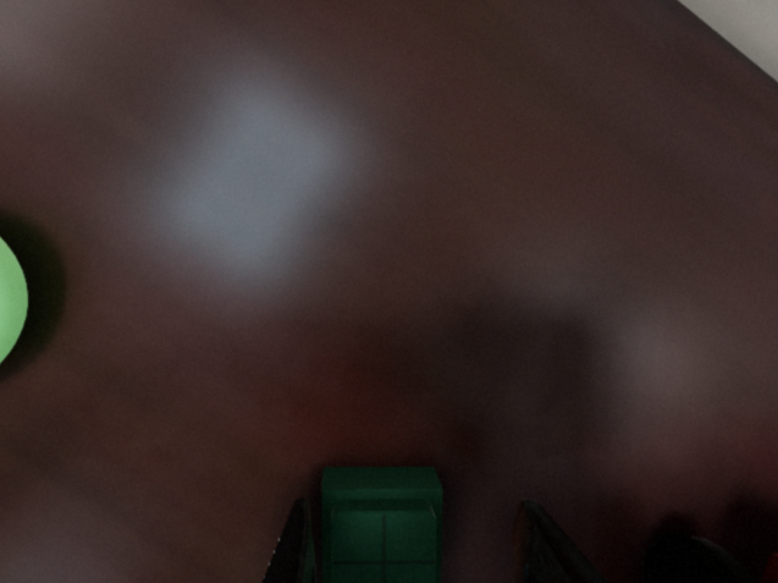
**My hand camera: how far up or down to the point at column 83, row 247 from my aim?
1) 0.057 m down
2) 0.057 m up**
2) 0.057 m up

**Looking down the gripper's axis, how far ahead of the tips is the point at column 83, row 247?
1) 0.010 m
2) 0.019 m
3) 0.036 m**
3) 0.036 m

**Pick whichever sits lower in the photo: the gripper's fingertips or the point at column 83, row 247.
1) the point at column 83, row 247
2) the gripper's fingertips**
2) the gripper's fingertips

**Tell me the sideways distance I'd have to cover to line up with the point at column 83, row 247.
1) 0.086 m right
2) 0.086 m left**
2) 0.086 m left

